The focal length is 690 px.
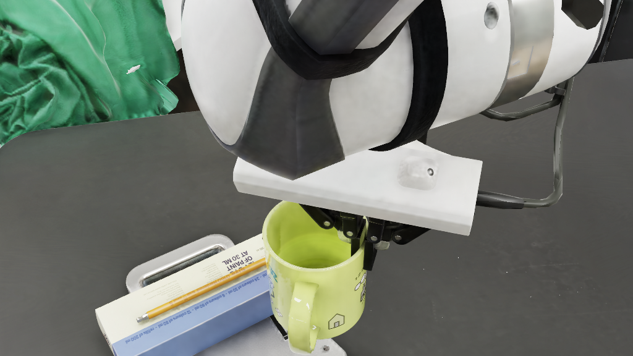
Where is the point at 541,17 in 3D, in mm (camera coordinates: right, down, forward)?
(86, -61, 263)

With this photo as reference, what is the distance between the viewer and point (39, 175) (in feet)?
2.991

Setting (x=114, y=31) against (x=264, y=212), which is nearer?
(x=264, y=212)

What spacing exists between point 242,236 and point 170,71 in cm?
45.3

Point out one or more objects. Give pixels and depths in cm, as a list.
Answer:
- orange rod [259,263]: 70.7 cm

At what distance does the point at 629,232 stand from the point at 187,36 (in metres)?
0.718

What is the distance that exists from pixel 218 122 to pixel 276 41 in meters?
0.067

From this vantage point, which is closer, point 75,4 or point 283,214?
point 283,214

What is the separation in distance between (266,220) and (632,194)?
0.545 meters

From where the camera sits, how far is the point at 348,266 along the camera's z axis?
52.7 cm

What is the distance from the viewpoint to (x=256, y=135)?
249mm

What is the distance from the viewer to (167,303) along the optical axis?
672 millimetres

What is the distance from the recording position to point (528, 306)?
2.466ft

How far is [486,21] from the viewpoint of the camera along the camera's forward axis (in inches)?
10.02

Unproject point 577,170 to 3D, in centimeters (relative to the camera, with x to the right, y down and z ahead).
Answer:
(34.4, -0.9, 90.8)

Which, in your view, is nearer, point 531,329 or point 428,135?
point 531,329

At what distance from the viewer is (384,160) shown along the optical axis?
1.220 ft

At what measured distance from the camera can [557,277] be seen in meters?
0.780
